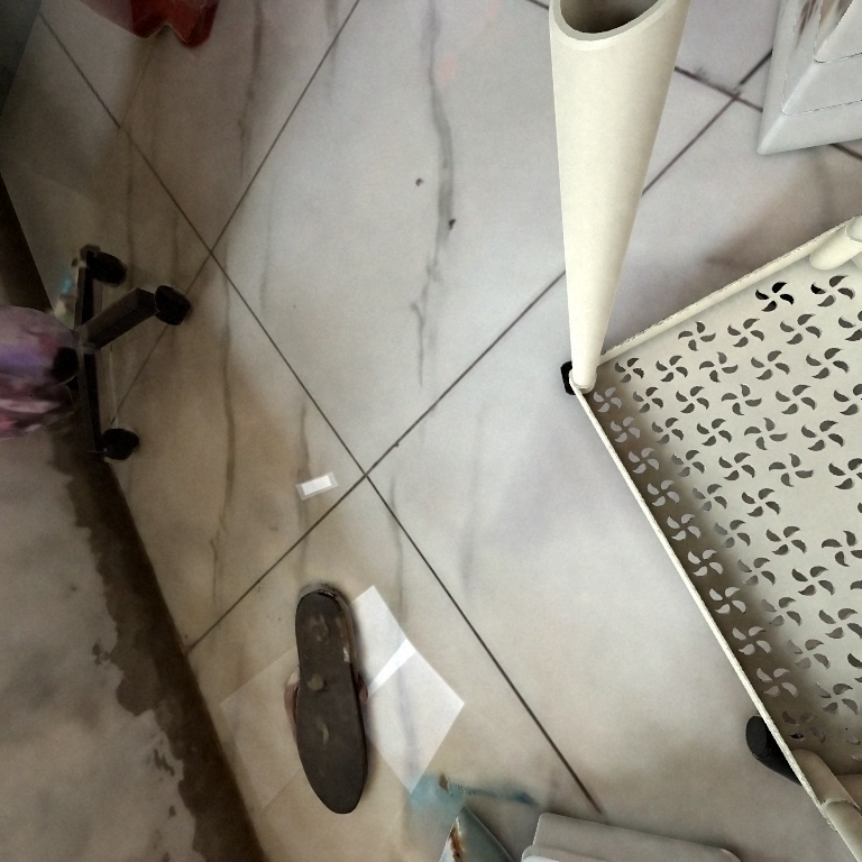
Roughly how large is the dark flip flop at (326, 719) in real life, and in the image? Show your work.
Actual size ~ 27.3 cm
Edges: (326, 589), (326, 807)
Apparent size = 807 - 589 = 218 px
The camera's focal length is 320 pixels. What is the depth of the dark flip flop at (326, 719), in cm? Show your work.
Distance = focal length * actual size / apparent size = 320 * 27.3 / 218 = 40.1 cm
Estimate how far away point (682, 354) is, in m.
0.25
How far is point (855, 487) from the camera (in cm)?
21.3
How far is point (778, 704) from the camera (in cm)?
22.5
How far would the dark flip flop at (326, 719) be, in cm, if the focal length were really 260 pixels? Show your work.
Distance = focal length * actual size / apparent size = 260 * 27.3 / 218 = 32.6 cm
